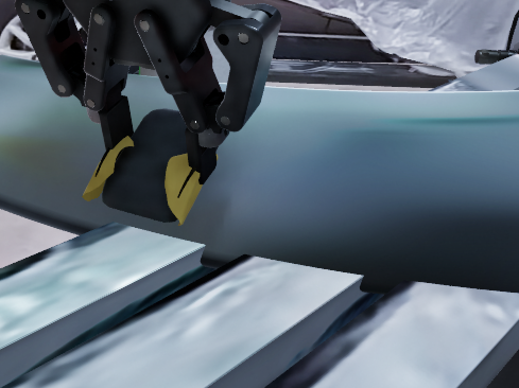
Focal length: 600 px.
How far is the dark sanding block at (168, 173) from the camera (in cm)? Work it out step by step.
Physical size ~ 5.6 cm
Edges: (114, 146), (200, 189)
Size in the image = sqrt((200 - 114)**2 + (189 - 146)**2) = 96 px
Depth = focal length * physical size / size in the image = 600 * 5.6 / 96 = 35.0 cm
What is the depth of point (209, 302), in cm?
28.2
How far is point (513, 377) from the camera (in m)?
1.058
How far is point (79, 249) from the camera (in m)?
0.319
